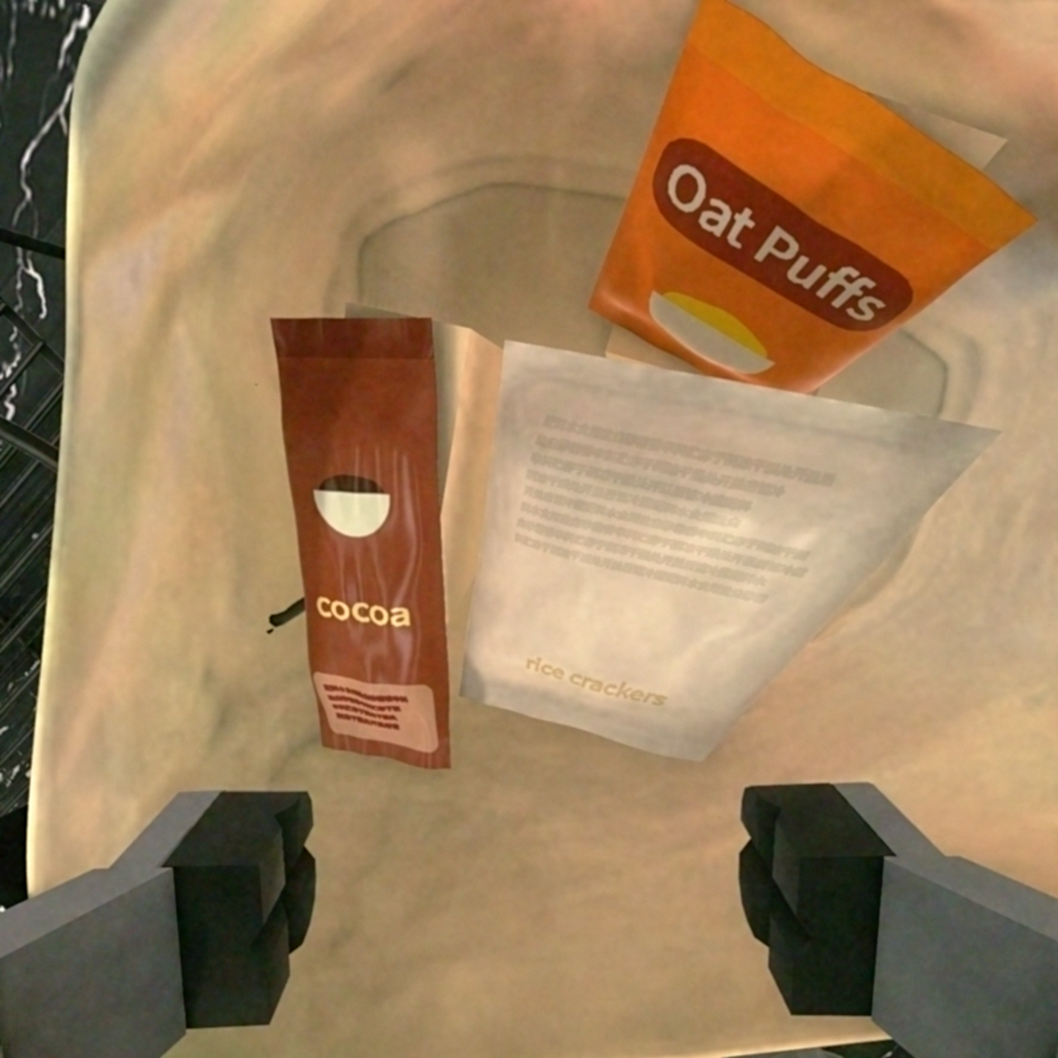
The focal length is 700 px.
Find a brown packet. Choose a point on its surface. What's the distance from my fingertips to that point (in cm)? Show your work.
Where the fingertips would meet: at (528, 833), depth: about 8.8 cm
Brown packet: at (357, 531), depth: about 18.3 cm
Forward = object depth - fingertip depth = 18.3 - 8.8 = 9.5 cm
Right of the fingertips: about -4.5 cm
Down from the fingertips: about -3.8 cm
Distance = sqrt(forward^2 + right^2 + down^2) = sqrt(9.5^2 + (-4.5)^2 + (-3.8)^2) = 11.2 cm
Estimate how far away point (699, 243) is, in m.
0.235
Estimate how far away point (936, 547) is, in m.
0.298
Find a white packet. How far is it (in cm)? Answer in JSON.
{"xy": [633, 556], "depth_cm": 17.4}
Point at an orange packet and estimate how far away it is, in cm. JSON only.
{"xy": [836, 192], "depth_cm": 19.6}
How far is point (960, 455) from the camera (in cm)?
15.7
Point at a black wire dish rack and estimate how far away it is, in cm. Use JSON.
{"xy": [44, 448], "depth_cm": 20.2}
